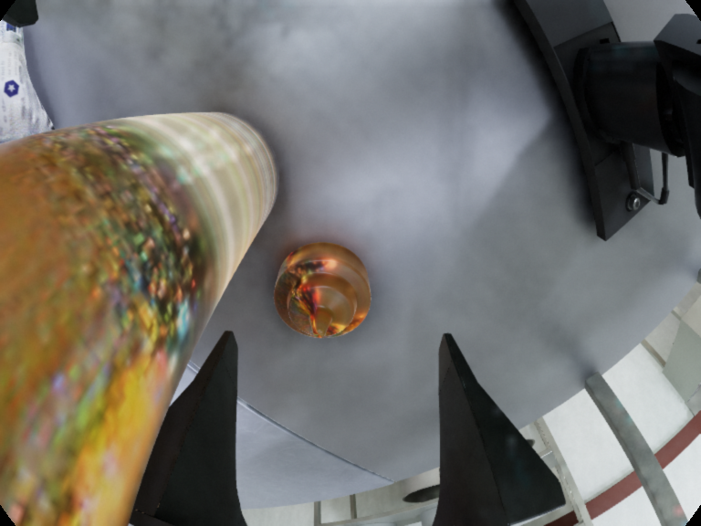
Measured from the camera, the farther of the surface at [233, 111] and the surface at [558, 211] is the surface at [558, 211].
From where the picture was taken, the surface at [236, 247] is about 82 mm away.
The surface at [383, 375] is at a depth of 229 mm.
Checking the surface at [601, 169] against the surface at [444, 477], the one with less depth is the surface at [444, 477].
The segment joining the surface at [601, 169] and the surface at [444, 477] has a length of 200 mm.
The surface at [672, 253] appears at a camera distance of 194 mm.
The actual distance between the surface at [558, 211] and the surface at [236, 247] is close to 200 mm.
